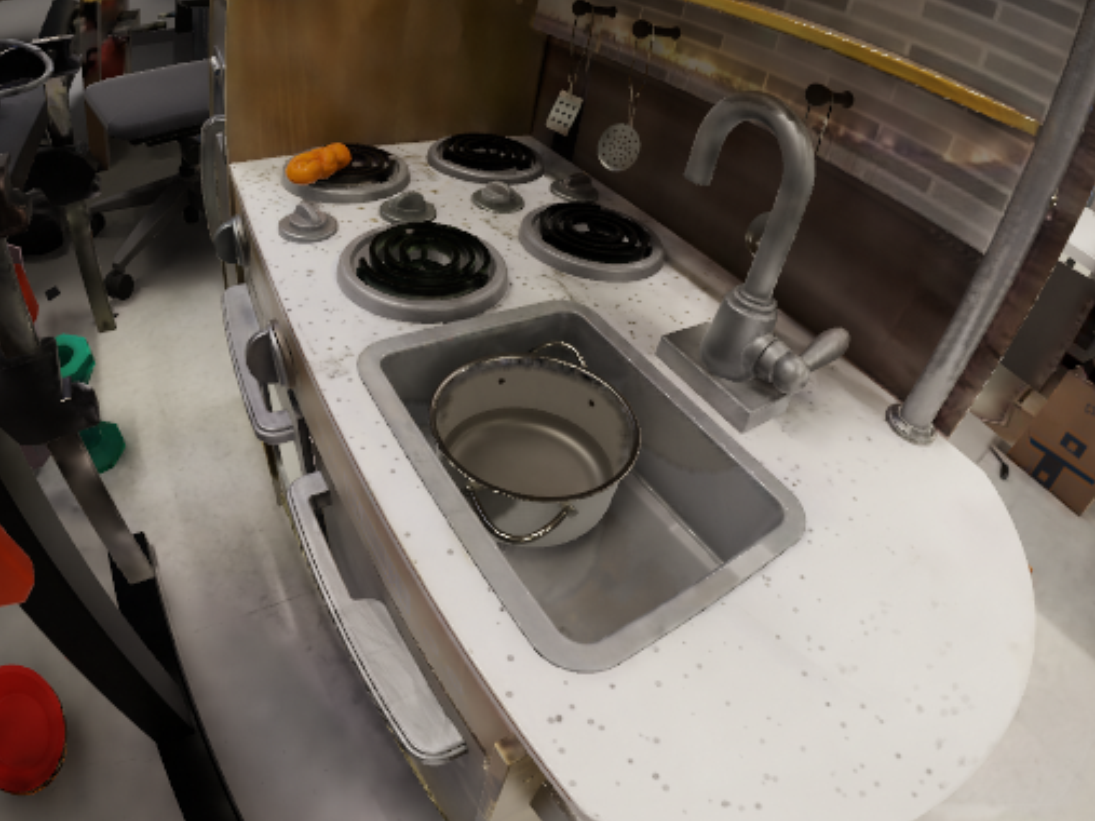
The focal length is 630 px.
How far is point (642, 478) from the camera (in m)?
0.44
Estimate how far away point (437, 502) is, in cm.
30.1
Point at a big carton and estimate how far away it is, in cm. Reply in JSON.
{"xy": [1089, 459], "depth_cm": 121.1}
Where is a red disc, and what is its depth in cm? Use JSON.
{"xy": [26, 722], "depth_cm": 44.2}
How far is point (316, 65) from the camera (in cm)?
56.8
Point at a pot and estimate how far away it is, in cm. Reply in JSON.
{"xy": [532, 450], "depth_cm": 43.7}
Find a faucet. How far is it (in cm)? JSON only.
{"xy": [705, 145], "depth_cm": 40.3}
